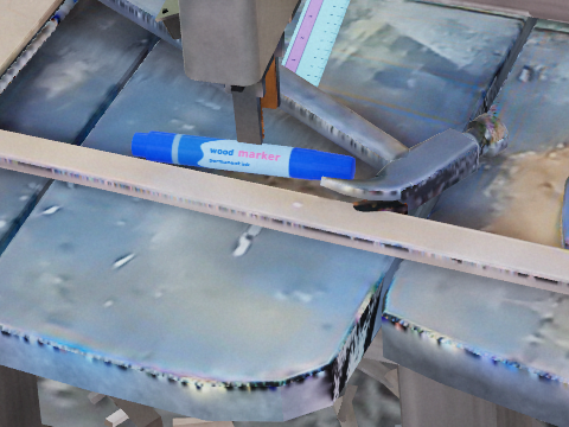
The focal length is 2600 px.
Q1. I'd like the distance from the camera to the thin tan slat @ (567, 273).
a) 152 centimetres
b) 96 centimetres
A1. a)

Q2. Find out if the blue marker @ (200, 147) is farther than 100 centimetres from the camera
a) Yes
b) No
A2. a)

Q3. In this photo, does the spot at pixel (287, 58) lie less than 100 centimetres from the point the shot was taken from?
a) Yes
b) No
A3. b)

